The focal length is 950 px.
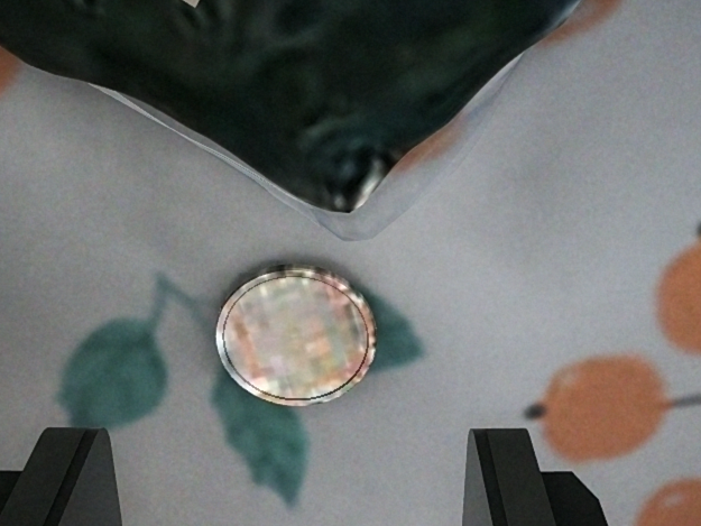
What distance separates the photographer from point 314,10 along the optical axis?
0.348 feet

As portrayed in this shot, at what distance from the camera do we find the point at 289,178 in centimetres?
12.2

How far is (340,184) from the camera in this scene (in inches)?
4.82

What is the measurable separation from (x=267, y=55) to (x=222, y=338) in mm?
52

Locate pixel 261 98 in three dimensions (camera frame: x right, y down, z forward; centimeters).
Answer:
(-1.1, -2.0, 11.5)

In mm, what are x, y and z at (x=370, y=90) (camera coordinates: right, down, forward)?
(2, -20, 112)

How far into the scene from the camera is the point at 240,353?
14.8 cm

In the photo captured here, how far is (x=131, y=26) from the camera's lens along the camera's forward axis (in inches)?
4.24

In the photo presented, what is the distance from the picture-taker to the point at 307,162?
12.1cm

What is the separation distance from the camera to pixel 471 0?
103mm

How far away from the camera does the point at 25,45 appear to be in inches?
4.40

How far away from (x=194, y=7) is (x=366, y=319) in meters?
0.06

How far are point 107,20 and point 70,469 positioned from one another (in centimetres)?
5.1

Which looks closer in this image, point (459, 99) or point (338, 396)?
point (459, 99)

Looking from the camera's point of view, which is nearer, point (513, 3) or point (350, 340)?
point (513, 3)

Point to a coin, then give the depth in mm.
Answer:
(329, 347), 148 mm
